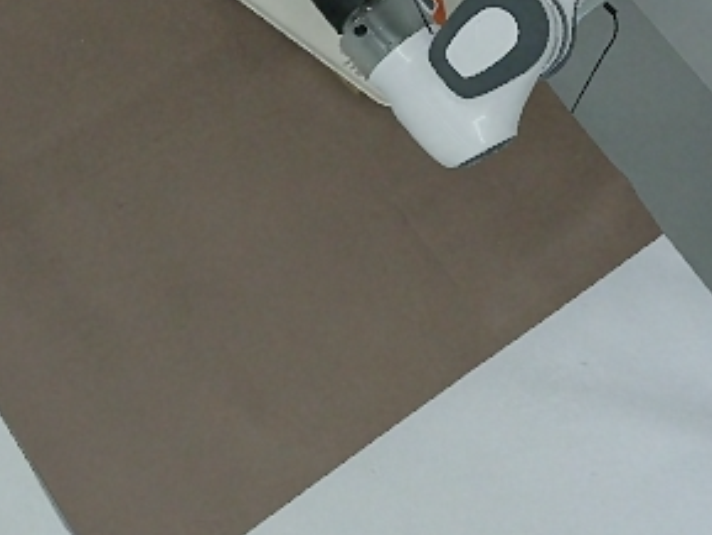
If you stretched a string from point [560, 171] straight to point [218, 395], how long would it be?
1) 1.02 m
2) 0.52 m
2

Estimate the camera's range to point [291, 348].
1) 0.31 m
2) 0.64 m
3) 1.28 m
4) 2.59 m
3

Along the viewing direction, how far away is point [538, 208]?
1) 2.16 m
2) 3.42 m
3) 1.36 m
3

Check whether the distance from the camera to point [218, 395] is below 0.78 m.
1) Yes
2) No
2

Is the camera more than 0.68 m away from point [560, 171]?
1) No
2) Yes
2

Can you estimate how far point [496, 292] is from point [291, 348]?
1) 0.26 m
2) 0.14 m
1

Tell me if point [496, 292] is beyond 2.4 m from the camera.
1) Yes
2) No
2

